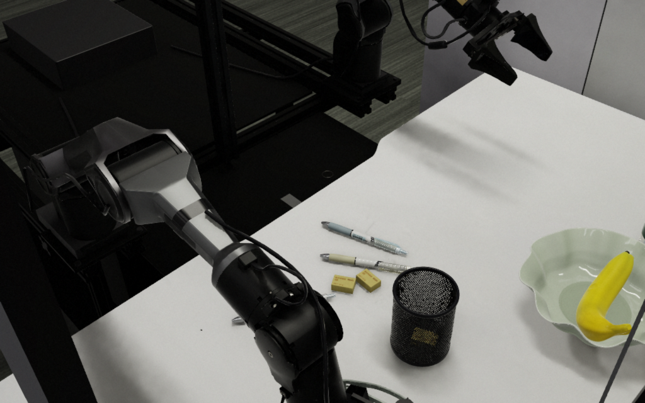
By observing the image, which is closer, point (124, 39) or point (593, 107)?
point (593, 107)

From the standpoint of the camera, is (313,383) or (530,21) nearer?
(313,383)

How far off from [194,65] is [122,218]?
34.04 inches

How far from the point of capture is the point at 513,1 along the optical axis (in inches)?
55.46

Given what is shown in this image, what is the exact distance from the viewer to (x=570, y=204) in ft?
3.745

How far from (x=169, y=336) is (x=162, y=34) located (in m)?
0.913

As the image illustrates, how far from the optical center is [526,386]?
87.7 centimetres

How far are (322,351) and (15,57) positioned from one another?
127.2 cm

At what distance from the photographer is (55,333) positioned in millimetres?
106

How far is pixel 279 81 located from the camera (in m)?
1.461

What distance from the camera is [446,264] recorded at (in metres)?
1.042

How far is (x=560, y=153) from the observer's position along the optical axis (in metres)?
1.249

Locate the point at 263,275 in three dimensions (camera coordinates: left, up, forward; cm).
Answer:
(5.3, -6.7, 62.6)

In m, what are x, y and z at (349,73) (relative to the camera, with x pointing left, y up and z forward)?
(-0.053, 0.248, 1.347)

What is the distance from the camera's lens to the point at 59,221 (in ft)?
3.472

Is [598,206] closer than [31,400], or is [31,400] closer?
[31,400]

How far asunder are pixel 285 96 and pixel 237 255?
824mm
